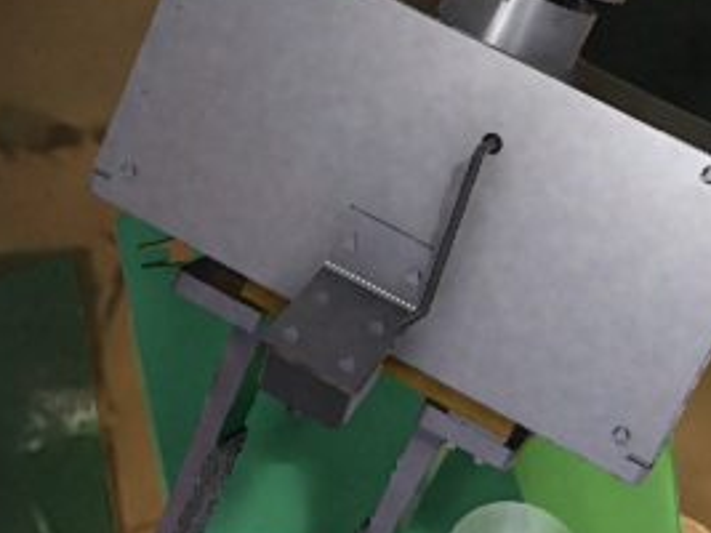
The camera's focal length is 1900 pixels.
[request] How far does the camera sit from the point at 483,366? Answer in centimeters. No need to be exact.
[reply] Its depth is about 48 cm.
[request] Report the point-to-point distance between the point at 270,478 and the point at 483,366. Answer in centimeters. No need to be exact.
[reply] Just about 13 cm.
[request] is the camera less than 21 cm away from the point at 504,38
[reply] no
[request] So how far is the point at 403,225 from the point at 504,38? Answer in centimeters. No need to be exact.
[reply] My estimate is 5 cm.
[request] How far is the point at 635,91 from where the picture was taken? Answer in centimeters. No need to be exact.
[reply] Roughly 49 cm from the viewpoint.
